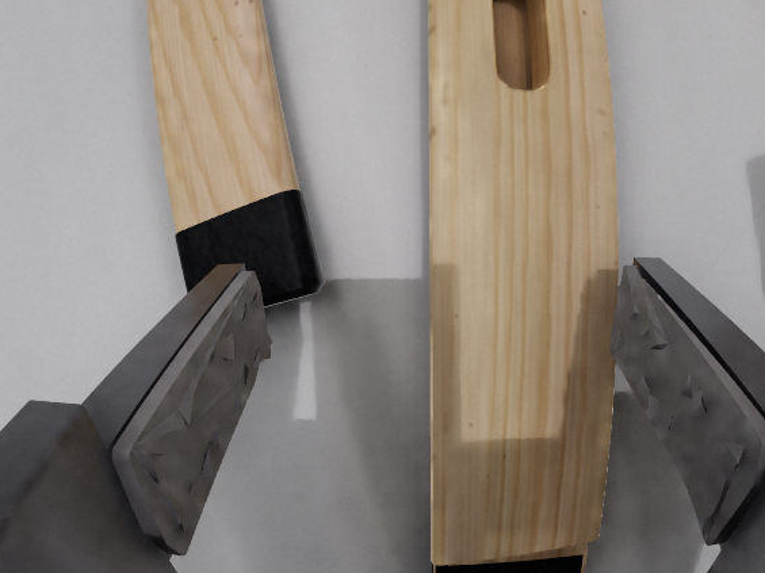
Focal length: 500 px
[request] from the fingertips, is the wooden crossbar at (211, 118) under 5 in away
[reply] yes
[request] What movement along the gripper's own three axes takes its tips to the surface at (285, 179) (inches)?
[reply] 1.2 left, then 0.5 up, then 1.3 forward
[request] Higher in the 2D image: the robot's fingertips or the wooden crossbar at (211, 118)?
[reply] the wooden crossbar at (211, 118)
